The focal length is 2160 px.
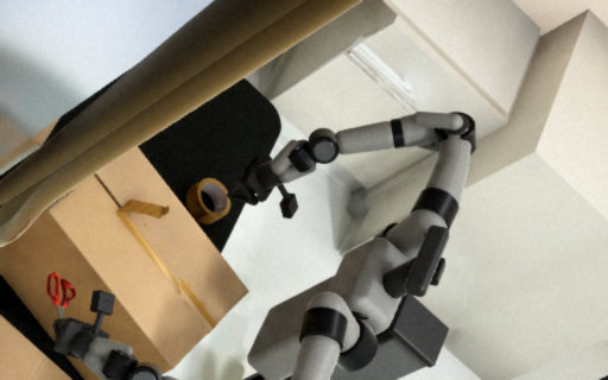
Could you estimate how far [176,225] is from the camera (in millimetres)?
4523

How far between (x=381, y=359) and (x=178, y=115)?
122.1cm

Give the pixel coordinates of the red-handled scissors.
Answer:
(64, 297)

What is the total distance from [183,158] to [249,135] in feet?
0.745

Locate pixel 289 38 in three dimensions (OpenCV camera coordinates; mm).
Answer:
(-22, -228, 3244)

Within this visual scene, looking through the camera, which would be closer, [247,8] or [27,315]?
[247,8]

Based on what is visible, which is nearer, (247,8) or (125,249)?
(247,8)

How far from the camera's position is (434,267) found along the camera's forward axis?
4302mm

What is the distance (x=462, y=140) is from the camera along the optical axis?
4.568 meters

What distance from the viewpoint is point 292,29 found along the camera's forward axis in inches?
127.21

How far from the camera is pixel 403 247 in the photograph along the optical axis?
14.688 ft

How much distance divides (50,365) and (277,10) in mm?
1460

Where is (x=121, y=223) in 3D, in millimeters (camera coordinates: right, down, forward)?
(-374, 69, 4427)

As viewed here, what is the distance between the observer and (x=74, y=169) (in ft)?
11.973

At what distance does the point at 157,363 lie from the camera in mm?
4397

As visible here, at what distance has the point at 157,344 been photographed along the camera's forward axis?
14.360 feet

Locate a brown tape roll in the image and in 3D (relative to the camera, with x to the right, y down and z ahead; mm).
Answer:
(191, 204), at (-254, 34, 4892)

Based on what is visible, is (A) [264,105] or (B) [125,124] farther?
(A) [264,105]

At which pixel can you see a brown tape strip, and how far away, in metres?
(127, 206), 4.433 metres

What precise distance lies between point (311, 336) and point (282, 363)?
38.7cm
